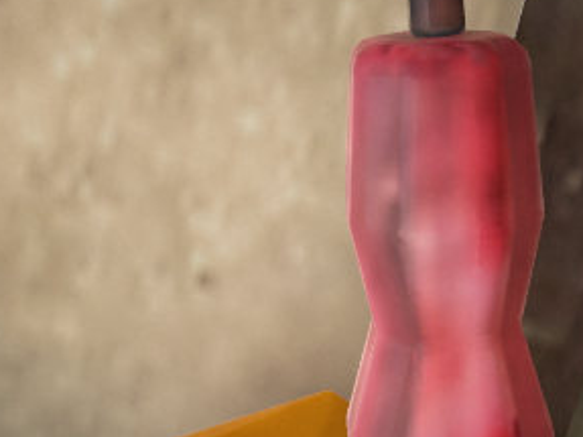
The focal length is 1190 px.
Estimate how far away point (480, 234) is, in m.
0.118
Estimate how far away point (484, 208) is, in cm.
11.8
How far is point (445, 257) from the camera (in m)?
0.119
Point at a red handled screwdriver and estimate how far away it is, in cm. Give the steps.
Pixel: (456, 273)
Edges: (360, 271), (532, 269)
Size in pixels = √((532 - 360)² + (271 - 269)²) = 172 px
True size ≈ 1.8 cm
Depth = focal length × true size / size in pixels = 1190 × 1.8 / 172 = 12.5 cm
